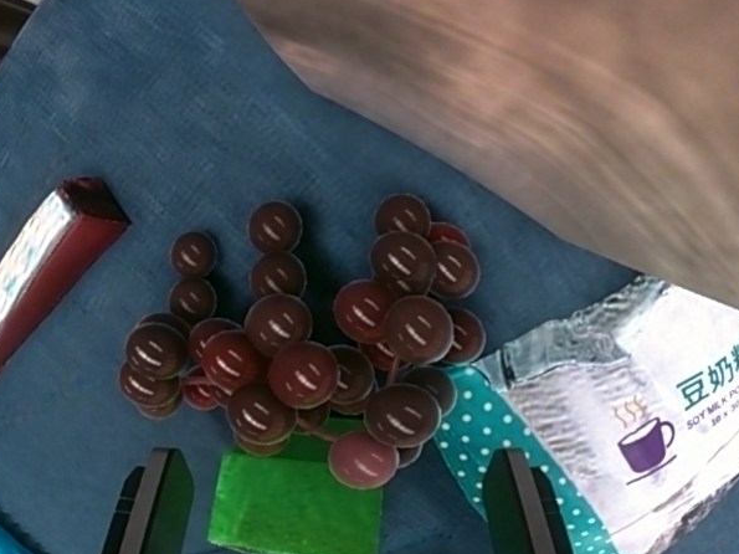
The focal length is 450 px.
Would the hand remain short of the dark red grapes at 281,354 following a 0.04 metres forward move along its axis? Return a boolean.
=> False
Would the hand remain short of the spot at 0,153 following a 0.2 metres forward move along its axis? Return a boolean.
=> False
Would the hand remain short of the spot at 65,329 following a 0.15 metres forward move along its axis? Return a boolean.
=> False
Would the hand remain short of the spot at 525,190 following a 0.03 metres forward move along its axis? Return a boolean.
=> True
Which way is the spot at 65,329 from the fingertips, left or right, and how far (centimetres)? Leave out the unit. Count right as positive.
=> -13.9
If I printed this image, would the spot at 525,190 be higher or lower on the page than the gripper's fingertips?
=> Higher
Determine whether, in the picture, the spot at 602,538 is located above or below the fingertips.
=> Below
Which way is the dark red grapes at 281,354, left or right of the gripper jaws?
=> left
